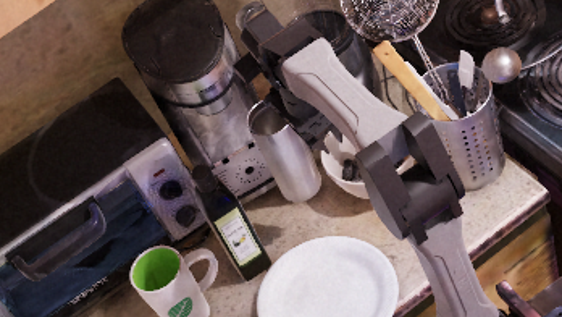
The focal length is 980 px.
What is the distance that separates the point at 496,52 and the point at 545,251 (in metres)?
0.427

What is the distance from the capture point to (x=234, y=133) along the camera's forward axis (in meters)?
1.728

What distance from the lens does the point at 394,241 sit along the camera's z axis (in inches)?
61.47

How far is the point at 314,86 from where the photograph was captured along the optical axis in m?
1.153

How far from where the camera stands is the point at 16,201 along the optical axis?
156.4 centimetres

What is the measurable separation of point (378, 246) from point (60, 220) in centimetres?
50.2

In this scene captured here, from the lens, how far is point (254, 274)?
158.9 cm

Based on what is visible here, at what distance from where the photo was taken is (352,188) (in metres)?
1.568

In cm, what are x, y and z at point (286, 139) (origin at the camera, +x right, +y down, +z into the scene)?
(0.9, -2.9, 154.2)

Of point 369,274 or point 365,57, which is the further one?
point 365,57

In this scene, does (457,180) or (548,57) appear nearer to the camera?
(457,180)

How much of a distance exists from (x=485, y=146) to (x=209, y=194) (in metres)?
0.428

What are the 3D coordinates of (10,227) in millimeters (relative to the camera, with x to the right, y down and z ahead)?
(-424, 107, 1532)

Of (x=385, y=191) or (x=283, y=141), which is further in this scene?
(x=283, y=141)

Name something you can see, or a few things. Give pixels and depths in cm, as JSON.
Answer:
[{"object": "white mug", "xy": [155, 266], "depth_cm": 152.8}, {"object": "ladle", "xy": [503, 59], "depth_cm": 145.1}, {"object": "toaster oven", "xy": [126, 175], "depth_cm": 154.6}, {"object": "dark bottle", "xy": [230, 225], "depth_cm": 149.0}]

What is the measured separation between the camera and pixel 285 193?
1.657 meters

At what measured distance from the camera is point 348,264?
1557 millimetres

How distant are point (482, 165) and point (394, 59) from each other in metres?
0.228
